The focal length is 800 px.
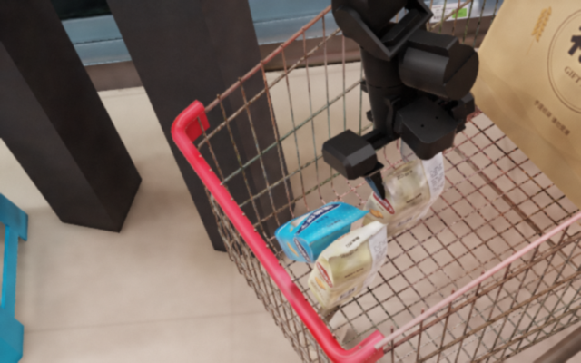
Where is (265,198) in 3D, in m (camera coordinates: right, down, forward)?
(-0.046, 0.031, 1.484)

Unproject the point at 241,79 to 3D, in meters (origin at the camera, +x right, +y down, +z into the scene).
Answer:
(-0.056, -0.119, 0.933)

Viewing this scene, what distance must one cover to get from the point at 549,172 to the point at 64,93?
846 millimetres

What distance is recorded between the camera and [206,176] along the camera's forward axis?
2.846 feet

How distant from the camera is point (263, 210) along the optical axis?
1.484m

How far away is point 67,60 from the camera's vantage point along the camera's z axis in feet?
4.688

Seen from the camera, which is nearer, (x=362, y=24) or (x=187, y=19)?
(x=362, y=24)

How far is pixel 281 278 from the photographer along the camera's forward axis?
0.788m

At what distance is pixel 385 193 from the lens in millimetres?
973

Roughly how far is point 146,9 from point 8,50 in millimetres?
306

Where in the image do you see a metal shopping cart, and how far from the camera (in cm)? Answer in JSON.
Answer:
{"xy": [320, 328], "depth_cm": 75.3}

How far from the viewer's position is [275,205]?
156.1 cm

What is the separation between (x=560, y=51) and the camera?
1048mm

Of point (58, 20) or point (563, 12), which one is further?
point (58, 20)

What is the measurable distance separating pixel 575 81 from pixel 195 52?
1.683 ft

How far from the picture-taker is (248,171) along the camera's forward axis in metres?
1.374

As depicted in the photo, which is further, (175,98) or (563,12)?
(175,98)

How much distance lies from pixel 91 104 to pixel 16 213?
369mm
